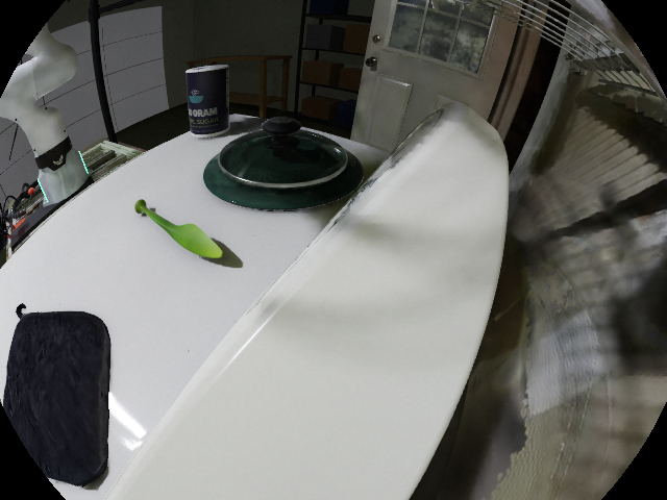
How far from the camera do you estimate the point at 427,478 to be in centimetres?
33.9

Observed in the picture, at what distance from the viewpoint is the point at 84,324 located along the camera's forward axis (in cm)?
14.4

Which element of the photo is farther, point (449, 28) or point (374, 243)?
point (449, 28)

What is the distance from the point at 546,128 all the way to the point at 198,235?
0.74 m

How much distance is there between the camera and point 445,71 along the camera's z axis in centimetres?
105.0

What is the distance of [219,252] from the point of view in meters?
0.21

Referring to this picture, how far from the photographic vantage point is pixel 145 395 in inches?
5.05

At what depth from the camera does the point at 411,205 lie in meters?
0.09

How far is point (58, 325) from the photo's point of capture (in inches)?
5.11

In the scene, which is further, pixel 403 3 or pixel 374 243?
pixel 403 3

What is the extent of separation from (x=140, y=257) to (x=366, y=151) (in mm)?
394

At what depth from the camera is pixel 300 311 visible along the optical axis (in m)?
0.08

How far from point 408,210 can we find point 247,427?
3.74 inches

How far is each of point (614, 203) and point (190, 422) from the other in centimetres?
45.8

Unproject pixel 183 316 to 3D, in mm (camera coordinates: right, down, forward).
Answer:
(-125, 55, 181)

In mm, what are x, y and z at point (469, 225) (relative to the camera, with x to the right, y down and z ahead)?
(53, -10, 89)

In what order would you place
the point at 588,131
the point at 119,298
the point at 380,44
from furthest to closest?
the point at 380,44 → the point at 588,131 → the point at 119,298
